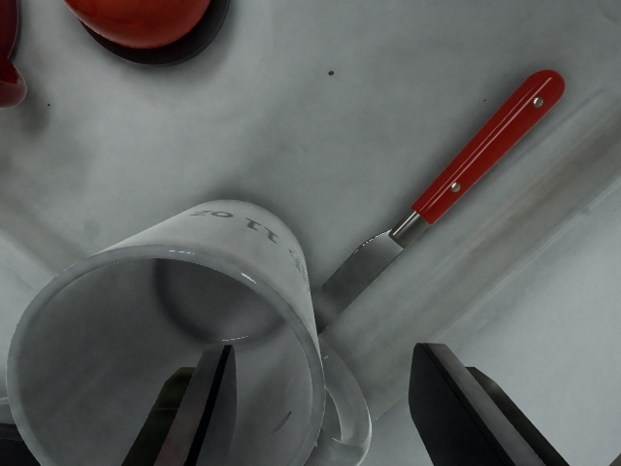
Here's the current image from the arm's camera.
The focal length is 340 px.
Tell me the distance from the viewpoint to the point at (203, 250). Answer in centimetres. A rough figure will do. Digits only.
8
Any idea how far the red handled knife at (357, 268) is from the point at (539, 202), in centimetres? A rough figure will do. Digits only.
9
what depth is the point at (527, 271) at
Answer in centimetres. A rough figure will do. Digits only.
16
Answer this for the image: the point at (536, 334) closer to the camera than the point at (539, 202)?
no
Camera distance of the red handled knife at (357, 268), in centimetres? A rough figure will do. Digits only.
18
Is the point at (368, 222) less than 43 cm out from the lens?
yes
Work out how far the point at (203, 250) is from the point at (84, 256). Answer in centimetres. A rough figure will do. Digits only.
13
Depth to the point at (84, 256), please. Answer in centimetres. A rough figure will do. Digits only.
17
